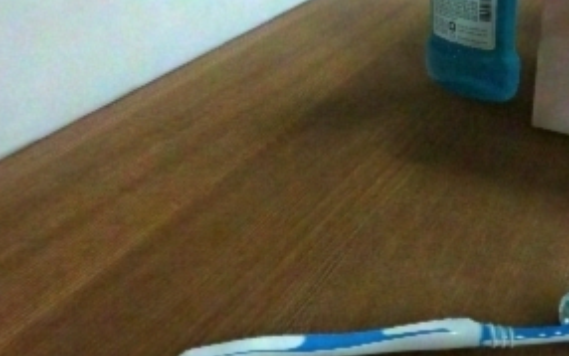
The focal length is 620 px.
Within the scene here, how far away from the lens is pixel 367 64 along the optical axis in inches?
20.01

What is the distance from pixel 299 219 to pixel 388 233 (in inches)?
1.97

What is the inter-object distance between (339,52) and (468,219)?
26.4 cm

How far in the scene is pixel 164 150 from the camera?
42.3 centimetres

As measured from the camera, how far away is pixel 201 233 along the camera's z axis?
1.111ft

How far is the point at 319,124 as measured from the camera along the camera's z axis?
0.427 meters

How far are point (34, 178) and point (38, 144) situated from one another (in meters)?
0.046

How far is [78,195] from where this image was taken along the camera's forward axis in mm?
388

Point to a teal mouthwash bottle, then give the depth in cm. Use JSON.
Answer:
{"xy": [474, 64], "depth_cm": 40.9}

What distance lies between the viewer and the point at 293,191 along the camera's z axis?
0.360 meters

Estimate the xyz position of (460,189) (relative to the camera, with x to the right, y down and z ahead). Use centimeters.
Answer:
(9.9, 0.7, 33.7)

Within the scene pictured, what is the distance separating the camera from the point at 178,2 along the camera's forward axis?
1.742 ft

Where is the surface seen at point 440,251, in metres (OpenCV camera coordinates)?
(0.076, 0.036, 0.295)

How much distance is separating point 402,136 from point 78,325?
212 millimetres

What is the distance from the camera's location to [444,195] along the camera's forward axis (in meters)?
0.334
